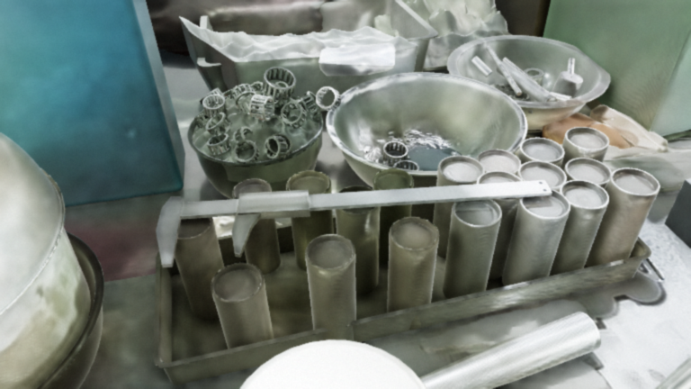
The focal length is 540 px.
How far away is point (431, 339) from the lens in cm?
45.0

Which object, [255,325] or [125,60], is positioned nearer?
[255,325]

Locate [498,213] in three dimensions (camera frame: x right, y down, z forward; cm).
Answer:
(12.0, 1.5, 42.7)

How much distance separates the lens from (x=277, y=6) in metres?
0.836

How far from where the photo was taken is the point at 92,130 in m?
0.560

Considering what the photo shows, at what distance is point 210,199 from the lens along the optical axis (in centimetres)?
62.2

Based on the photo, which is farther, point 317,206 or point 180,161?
point 180,161

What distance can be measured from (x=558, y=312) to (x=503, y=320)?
1.94 inches

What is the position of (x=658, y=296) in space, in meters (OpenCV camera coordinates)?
(0.275, 0.090, 0.478)

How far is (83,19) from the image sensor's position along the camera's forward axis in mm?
491

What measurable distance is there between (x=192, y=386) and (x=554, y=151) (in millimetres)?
371

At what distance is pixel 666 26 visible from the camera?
586 mm

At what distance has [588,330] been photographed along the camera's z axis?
1.362ft

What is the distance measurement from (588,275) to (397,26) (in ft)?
1.750

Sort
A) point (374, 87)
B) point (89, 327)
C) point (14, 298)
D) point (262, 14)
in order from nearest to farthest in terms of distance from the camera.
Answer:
point (14, 298), point (89, 327), point (374, 87), point (262, 14)

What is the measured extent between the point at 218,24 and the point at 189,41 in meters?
0.133

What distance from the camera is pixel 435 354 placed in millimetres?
439

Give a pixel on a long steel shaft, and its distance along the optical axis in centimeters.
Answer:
[508, 360], 40.1 centimeters

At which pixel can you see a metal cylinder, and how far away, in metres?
(324, 257), 0.391 metres

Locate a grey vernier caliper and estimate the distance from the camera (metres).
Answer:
(256, 203), 0.424 metres
